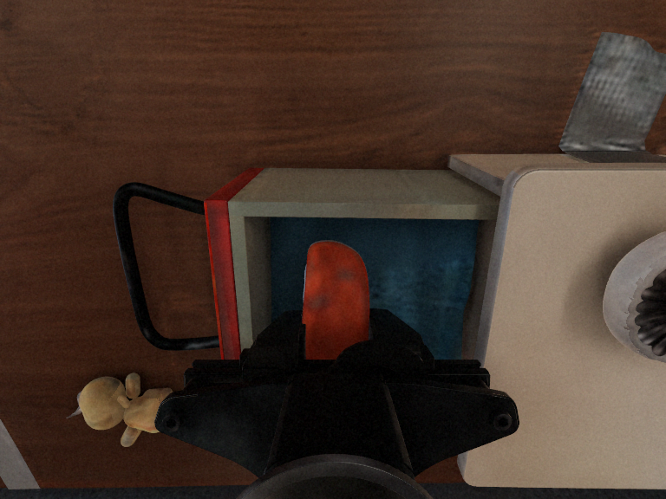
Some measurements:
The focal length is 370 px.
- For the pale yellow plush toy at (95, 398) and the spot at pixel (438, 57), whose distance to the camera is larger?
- the pale yellow plush toy at (95, 398)
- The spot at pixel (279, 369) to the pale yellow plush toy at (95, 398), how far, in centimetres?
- about 21.6 cm
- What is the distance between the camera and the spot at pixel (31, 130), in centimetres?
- about 21.8 cm
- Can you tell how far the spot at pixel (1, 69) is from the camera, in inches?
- about 8.1 in
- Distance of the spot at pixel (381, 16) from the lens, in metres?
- about 0.196 m
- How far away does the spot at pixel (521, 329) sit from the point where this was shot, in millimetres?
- about 145 mm
